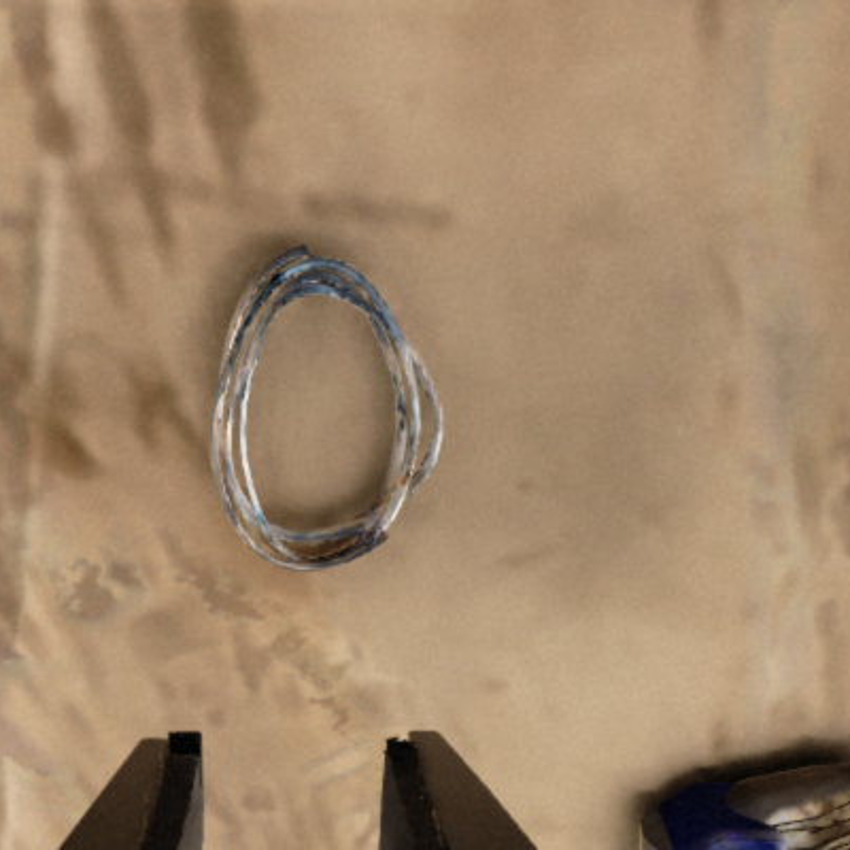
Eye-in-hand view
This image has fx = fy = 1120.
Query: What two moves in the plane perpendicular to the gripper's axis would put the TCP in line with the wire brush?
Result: right 7.4 cm; down 5.7 cm
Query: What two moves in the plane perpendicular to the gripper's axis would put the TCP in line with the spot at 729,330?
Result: right 5.7 cm; up 1.8 cm
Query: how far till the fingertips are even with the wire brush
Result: 5.5 cm
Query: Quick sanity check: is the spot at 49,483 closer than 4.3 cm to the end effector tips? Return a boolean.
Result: false
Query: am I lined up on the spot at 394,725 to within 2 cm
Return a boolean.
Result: false
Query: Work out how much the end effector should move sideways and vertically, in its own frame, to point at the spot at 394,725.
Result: right 1.7 cm; down 5.0 cm
